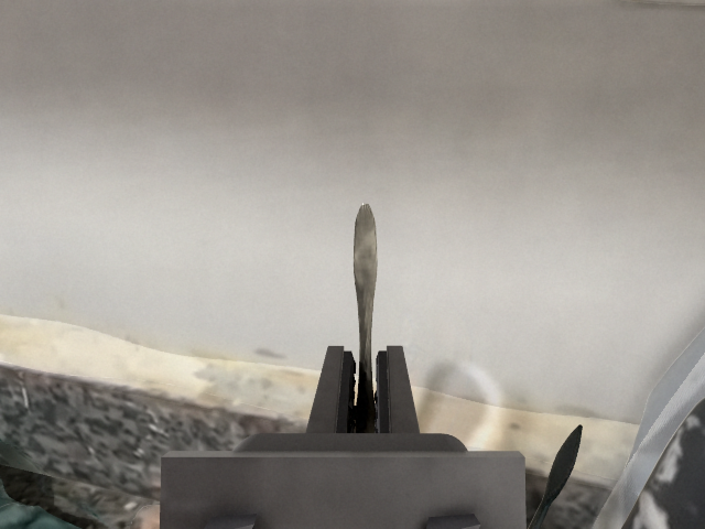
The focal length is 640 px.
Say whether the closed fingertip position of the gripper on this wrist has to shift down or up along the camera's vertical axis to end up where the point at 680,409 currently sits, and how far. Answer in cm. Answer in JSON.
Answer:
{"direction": "down", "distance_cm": 2.3}

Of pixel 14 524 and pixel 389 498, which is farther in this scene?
pixel 14 524

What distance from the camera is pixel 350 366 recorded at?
0.151 metres

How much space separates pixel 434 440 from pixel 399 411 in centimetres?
7.1

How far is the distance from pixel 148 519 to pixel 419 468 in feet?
1.138

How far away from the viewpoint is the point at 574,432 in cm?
18.3

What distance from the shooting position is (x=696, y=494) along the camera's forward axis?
14.4cm

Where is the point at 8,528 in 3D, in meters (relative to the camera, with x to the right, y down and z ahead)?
(-0.168, 0.129, 0.318)

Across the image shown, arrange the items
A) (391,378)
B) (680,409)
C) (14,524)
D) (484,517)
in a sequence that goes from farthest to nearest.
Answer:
(14,524) → (680,409) → (391,378) → (484,517)

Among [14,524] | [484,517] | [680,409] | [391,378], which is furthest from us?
[14,524]

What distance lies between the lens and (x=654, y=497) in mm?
154

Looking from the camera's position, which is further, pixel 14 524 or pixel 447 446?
pixel 14 524

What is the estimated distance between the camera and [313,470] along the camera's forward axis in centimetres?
4.7

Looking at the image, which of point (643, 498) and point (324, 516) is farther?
point (643, 498)

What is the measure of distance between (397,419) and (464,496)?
0.270ft

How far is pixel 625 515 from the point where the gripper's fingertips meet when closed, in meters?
0.152

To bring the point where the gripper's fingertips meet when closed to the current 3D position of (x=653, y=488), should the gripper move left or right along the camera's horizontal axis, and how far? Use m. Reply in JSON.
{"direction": "right", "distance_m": 0.071}

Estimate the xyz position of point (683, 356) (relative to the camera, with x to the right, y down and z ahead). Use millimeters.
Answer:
(132, 37, 250)

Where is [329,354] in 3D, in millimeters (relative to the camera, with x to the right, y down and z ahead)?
(-5, 22, 155)

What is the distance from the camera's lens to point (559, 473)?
18.3 cm

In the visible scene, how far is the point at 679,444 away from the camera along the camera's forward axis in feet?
0.502

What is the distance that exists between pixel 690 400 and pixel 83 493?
32.3cm

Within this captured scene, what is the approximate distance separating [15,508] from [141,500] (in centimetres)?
6.8

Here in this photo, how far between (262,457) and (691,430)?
0.139 m

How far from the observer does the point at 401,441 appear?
0.198ft

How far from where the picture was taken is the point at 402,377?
144 mm

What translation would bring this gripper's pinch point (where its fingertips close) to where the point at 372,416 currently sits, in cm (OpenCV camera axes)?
(0.2, 0.7, -0.1)
